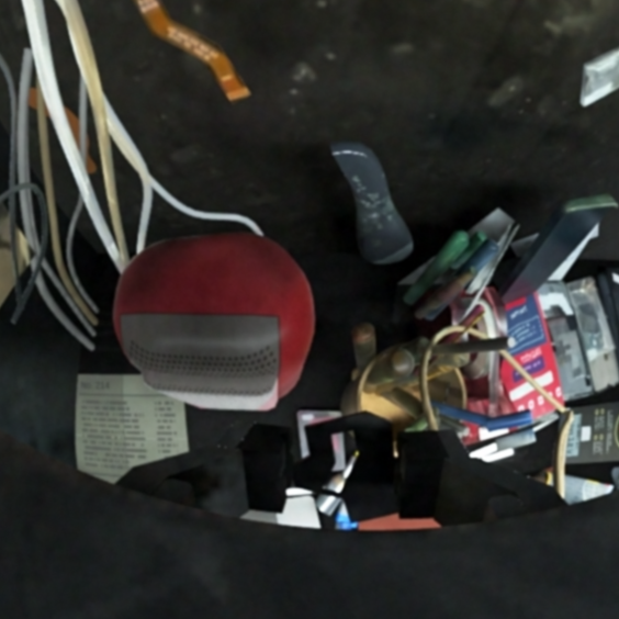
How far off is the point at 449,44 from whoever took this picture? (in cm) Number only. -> 15
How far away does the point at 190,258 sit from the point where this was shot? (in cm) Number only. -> 19
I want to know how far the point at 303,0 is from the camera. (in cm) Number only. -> 13
